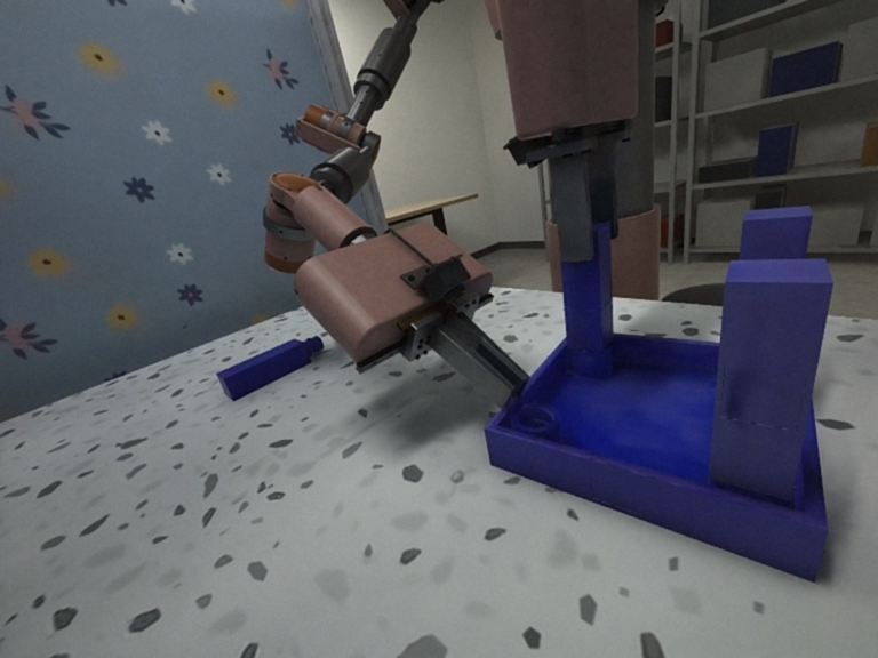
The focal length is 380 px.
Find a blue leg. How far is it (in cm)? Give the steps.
Position in the image: (750, 411)
Endpoints: (739, 487), (783, 259)
Size in pixels = √((783 - 739)² + (487 - 259)²) = 232 px
Actual size ≈ 10.3 cm
Depth = focal length × actual size / size in pixels = 380 × 10.3 / 232 = 16.9 cm
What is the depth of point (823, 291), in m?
0.13
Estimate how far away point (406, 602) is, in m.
0.19
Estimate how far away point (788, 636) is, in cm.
15.0
